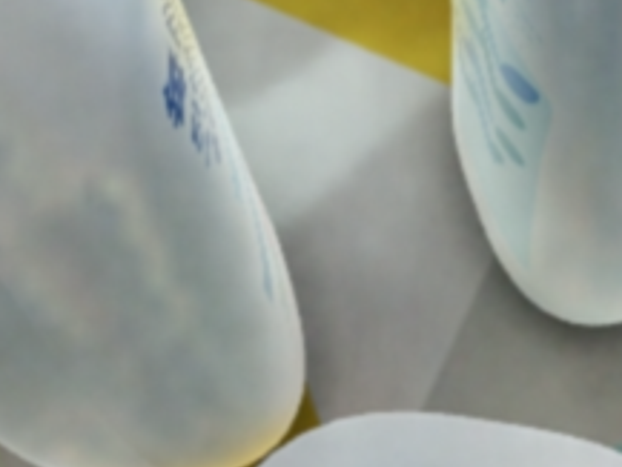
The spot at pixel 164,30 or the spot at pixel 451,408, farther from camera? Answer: the spot at pixel 451,408
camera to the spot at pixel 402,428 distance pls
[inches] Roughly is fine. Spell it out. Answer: six inches
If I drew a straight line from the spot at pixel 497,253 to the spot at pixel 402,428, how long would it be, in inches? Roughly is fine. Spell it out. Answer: eight inches
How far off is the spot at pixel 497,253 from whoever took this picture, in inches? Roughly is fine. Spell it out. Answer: fourteen inches
